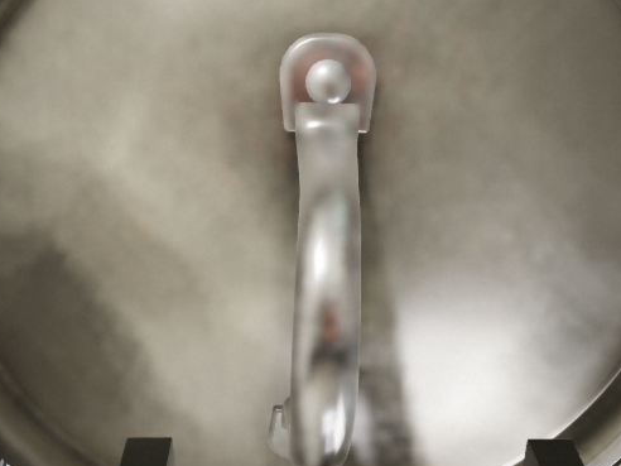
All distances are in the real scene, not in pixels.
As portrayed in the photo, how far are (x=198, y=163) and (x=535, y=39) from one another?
73 millimetres

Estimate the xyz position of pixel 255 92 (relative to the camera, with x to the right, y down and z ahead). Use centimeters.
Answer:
(-1.1, -2.8, 16.7)

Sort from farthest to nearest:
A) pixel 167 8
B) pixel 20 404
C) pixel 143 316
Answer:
pixel 20 404, pixel 143 316, pixel 167 8

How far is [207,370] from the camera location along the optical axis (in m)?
0.195

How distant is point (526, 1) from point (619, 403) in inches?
4.24

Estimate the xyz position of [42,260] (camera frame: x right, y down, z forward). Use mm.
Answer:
(-61, 6, 188)

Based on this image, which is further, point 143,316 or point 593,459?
point 593,459

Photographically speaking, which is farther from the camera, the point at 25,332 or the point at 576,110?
the point at 25,332

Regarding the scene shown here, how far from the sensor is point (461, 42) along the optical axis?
16.8 cm

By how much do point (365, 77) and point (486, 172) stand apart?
34 millimetres

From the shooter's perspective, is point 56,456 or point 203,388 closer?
point 203,388

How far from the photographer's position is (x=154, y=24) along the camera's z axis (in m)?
0.166

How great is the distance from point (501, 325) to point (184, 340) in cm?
7.3

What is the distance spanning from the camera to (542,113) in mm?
175

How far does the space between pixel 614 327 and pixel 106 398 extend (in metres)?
0.127

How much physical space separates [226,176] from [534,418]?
0.107 metres

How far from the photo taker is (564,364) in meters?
0.207

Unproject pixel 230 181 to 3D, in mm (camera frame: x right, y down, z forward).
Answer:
(-17, -11, 173)

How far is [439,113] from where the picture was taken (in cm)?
17.0

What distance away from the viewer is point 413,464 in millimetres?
218

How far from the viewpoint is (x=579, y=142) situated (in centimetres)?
18.0

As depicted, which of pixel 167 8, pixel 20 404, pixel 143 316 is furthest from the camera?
pixel 20 404

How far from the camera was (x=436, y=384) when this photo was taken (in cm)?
19.9
